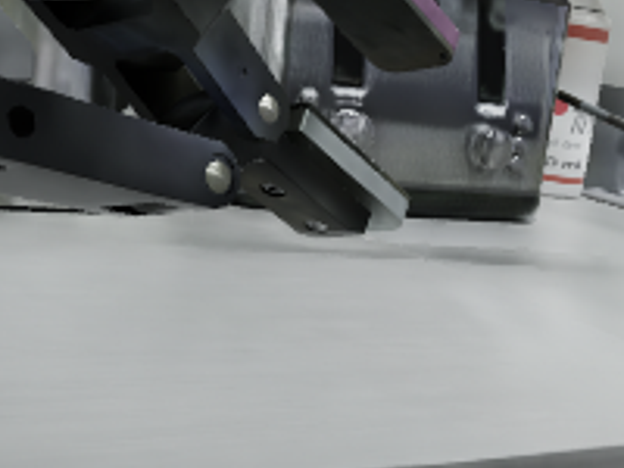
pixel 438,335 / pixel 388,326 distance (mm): 23
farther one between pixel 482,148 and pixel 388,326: pixel 482,148
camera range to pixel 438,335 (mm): 581
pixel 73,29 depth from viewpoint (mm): 232
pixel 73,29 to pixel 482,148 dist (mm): 702
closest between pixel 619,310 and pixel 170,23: pixel 170,23
